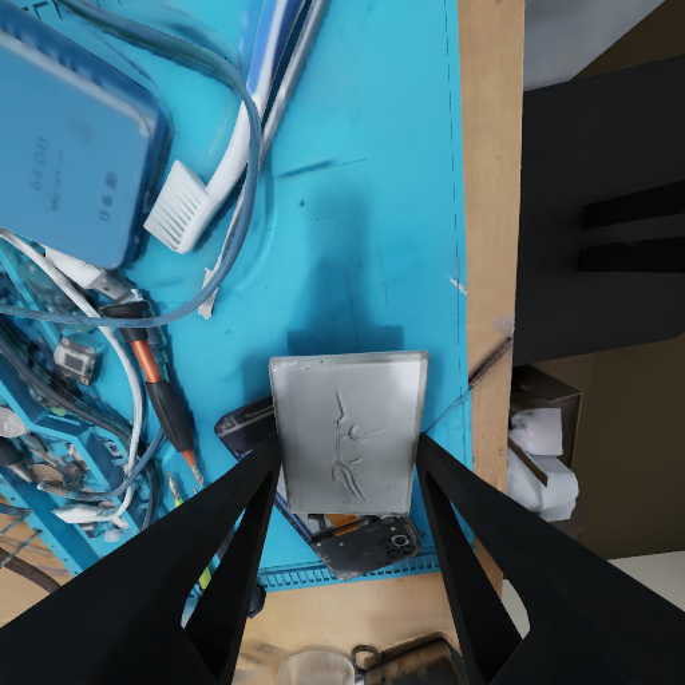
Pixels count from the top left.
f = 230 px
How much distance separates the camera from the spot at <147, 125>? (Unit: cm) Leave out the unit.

9.0

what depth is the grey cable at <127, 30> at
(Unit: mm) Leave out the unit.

82

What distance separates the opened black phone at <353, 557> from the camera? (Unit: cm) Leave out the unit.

16.6

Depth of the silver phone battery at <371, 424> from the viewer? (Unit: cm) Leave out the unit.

9.5

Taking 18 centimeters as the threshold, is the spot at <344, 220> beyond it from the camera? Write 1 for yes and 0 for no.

0

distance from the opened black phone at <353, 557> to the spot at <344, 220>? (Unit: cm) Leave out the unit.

22.2

